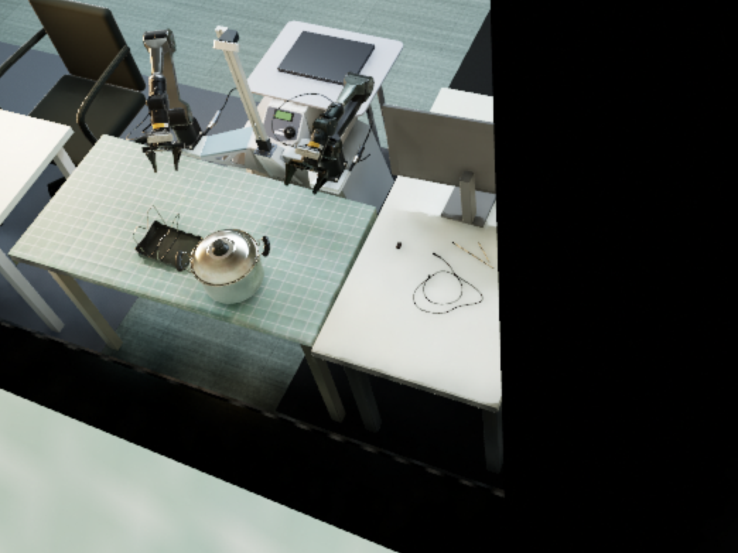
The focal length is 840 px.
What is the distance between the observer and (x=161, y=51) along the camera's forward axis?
2892 millimetres

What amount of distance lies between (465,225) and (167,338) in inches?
59.36

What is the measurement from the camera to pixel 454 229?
278.9cm

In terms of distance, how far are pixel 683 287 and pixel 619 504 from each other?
3.920ft

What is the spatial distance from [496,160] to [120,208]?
1.934 m

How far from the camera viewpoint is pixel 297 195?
2968mm

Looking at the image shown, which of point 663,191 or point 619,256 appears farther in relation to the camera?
point 619,256

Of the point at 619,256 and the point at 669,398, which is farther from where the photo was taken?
the point at 669,398

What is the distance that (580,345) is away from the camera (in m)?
1.876

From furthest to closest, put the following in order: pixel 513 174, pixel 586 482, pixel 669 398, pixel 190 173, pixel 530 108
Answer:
pixel 190 173 > pixel 586 482 > pixel 669 398 > pixel 513 174 > pixel 530 108

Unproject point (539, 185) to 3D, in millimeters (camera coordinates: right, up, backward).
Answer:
(304, 162, -1488)

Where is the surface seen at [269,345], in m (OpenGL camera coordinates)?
(-0.417, -0.290, -3.522)

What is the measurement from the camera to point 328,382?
119.07 inches

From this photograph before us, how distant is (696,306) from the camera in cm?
157.9

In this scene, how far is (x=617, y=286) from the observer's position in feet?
5.364

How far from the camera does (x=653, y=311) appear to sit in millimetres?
1652

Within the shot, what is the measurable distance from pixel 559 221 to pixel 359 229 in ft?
4.444
